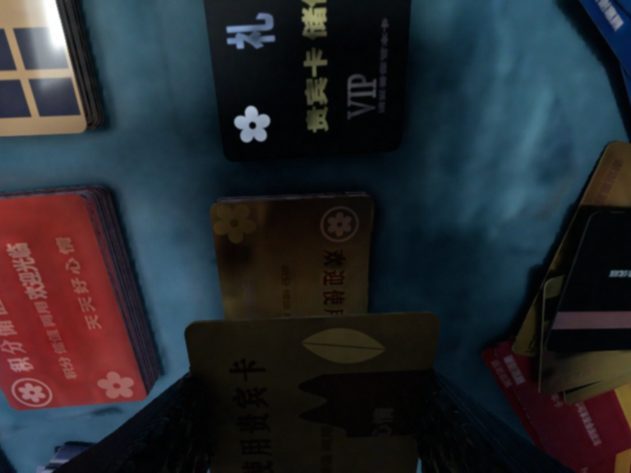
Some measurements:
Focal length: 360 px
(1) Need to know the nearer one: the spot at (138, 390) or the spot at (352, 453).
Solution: The spot at (352, 453).
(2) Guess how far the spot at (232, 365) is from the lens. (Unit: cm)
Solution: Around 7.8 cm.
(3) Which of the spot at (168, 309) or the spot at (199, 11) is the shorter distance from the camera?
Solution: The spot at (199, 11).
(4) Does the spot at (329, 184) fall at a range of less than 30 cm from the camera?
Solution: Yes.
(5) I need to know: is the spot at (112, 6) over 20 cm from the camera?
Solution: No.
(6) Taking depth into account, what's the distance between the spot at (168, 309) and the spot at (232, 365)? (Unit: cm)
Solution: Around 7.4 cm.
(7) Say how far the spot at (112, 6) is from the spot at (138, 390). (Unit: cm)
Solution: Around 13.2 cm.
